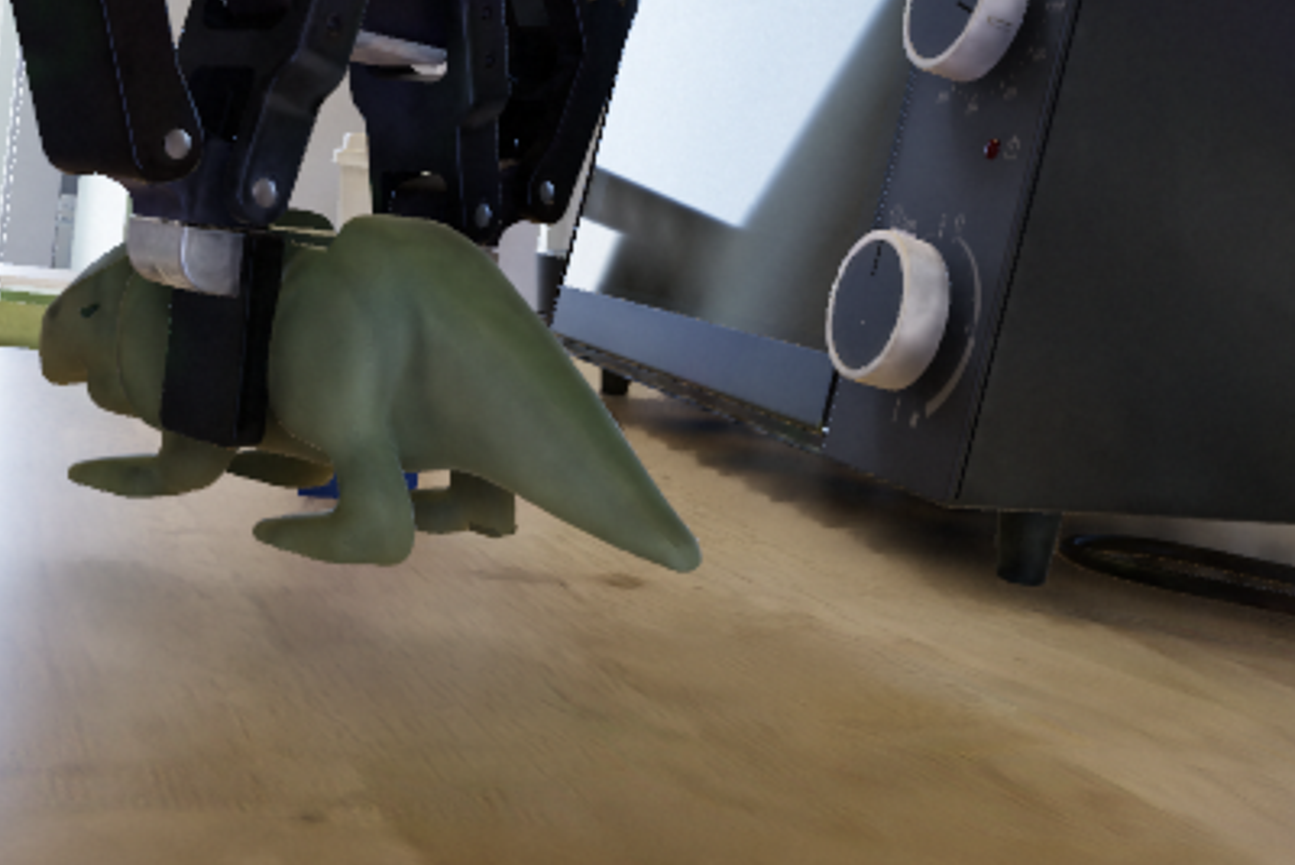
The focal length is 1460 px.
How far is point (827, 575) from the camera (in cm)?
38.0
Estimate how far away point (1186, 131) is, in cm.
39.3
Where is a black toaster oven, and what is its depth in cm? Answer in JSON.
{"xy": [1034, 173], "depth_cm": 37.7}
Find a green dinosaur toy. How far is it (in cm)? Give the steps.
Location: (380, 374)
Edges: (368, 563), (375, 214)
Apparent size = √((375 - 368)² + (563 - 214)²) = 349 px
True size ≈ 5.9 cm
Depth = focal length · true size / apparent size = 1460 · 5.9 / 349 = 24.7 cm
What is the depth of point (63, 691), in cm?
23.2
